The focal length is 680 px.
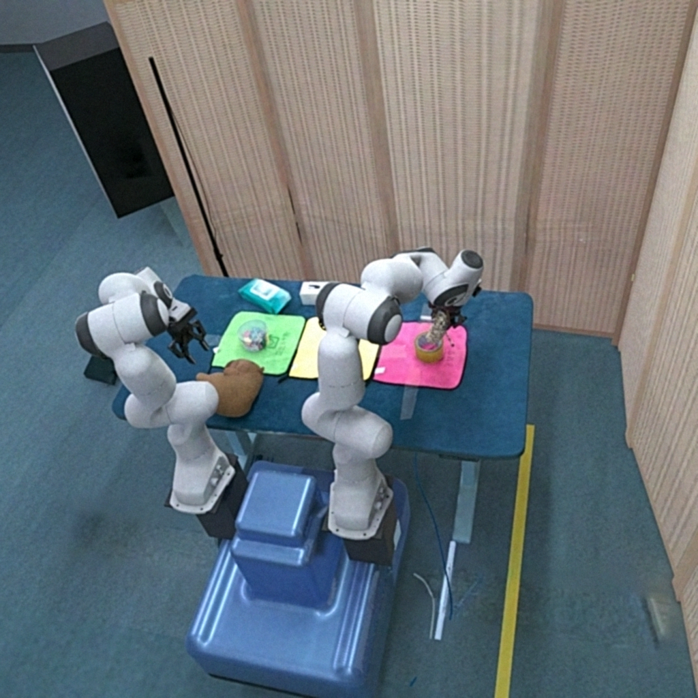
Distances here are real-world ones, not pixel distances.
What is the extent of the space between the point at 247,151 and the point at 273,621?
1854mm

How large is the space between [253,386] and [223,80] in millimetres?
1252

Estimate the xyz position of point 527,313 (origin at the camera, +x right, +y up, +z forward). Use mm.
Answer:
(625, 125, 2400)

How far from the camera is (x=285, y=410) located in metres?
2.256

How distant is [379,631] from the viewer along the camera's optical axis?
2.167 metres

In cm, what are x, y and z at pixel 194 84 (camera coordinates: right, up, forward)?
(-59.6, 102.2, 264.1)

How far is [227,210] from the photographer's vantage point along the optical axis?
3.071m

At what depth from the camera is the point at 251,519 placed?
1.965 m

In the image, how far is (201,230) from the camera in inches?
122.75

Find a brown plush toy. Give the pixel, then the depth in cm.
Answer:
(236, 388), 218.0 cm

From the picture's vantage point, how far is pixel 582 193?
2.662 m

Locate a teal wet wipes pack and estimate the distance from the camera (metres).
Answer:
[271, 303], 2.563 metres

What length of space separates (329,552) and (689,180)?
155.2cm

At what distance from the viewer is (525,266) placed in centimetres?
300.4

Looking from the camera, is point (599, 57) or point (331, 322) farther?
point (599, 57)

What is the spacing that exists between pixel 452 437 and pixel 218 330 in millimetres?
982

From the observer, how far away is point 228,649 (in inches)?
83.16

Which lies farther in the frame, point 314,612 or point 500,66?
point 500,66

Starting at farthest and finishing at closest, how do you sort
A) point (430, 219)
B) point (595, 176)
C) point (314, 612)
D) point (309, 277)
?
point (309, 277) > point (430, 219) > point (595, 176) > point (314, 612)

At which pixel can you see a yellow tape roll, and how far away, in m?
(430, 356), 2.275 m
